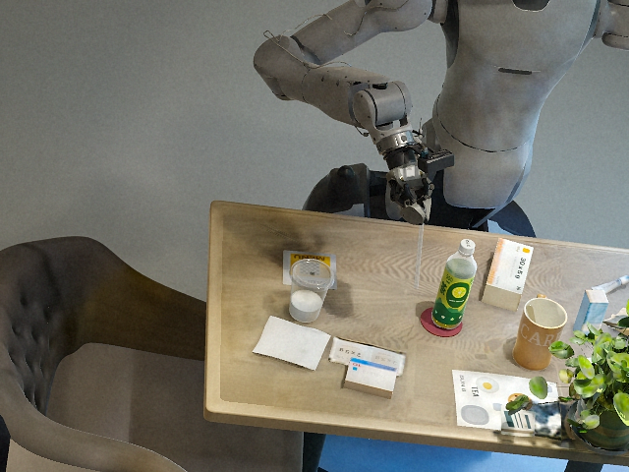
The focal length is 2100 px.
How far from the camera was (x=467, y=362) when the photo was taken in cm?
430.6

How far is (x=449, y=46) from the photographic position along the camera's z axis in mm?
4384

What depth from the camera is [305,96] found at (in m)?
4.28

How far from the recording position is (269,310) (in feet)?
14.19

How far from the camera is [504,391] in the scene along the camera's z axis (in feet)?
13.96

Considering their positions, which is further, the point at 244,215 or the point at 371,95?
the point at 244,215

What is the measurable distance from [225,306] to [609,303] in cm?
84.5

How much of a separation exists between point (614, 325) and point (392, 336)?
49.3 cm

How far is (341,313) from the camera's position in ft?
14.29

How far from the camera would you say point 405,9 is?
14.070 ft

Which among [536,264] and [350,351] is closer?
[350,351]

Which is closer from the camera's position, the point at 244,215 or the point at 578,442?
the point at 578,442

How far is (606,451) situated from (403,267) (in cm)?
62.8

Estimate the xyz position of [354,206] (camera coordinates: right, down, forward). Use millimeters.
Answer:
(98, -74, 5193)

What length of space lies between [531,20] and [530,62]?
91 millimetres

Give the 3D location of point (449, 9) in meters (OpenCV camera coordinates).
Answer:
(0.276, -0.463, 4.301)

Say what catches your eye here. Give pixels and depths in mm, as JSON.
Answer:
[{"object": "brown mug", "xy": [551, 325], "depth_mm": 4328}, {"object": "clear cup", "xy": [302, 300], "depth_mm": 4267}, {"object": "plant saucer", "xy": [603, 451], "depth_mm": 4157}, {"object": "white paper sheet", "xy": [285, 337], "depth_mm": 4263}, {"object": "green potted plant", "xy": [597, 386], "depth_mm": 3990}, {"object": "green tea bottle", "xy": [454, 291], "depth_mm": 4290}]

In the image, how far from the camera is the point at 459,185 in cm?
462.0
